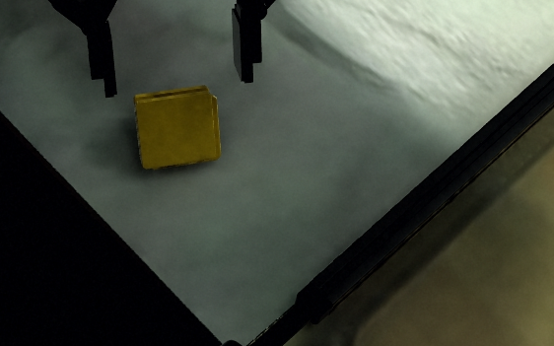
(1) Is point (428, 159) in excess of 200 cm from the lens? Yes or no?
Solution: No.
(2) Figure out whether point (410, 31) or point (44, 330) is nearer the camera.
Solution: Point (410, 31).
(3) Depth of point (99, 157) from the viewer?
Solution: About 76.0 cm.
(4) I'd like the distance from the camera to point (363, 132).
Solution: About 78.6 cm.
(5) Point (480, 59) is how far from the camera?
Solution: About 82.0 cm.
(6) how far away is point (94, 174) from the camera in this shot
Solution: About 75.4 cm.
